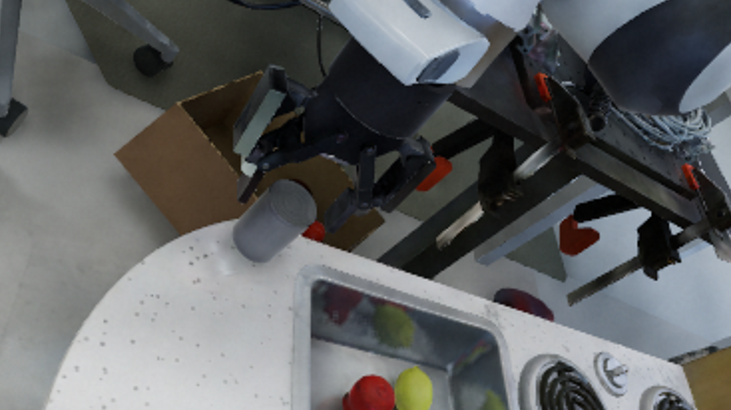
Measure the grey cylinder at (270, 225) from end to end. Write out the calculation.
Real size ≈ 7.3 cm
Edge pixels: (242, 254), (306, 190)
Size in pixels = √((306 − 242)² + (254 − 190)²) = 91 px
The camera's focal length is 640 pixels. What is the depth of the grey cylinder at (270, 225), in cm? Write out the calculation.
Depth = focal length × real size ÷ size in pixels = 640 × 7.3 ÷ 91 = 51.3 cm
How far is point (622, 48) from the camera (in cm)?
37.3
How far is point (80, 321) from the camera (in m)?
0.979
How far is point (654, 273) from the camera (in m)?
0.790
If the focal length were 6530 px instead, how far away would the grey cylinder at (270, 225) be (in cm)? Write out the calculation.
Depth = focal length × real size ÷ size in pixels = 6530 × 7.3 ÷ 91 = 523.8 cm
